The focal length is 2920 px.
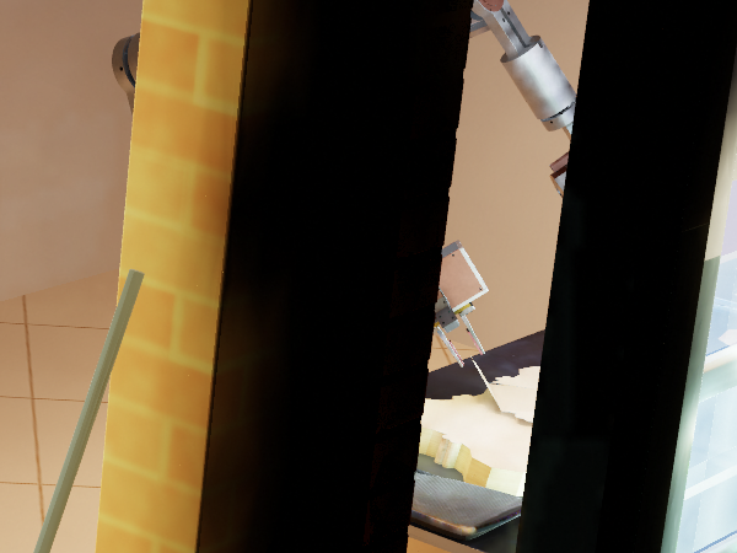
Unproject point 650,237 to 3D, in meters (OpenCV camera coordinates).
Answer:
(0.358, -0.049, 3.706)

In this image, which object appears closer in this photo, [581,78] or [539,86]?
[581,78]

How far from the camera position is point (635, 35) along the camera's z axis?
11.920 feet

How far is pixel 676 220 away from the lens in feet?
12.31

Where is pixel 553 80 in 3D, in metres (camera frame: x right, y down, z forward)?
(0.320, -0.339, 5.058)

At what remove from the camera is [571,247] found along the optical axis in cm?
374.6

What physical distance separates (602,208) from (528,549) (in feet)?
1.59

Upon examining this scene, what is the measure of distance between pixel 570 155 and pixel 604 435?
36.6cm

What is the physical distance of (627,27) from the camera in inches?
143.25

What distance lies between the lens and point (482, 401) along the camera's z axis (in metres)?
4.51

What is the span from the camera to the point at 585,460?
12.446ft

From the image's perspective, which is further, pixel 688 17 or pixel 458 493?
pixel 458 493

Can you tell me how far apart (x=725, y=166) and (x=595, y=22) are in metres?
0.32

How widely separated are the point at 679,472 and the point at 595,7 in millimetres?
698

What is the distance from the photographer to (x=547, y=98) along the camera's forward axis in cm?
506.3

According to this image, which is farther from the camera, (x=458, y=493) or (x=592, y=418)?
(x=458, y=493)

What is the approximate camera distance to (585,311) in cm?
375.1
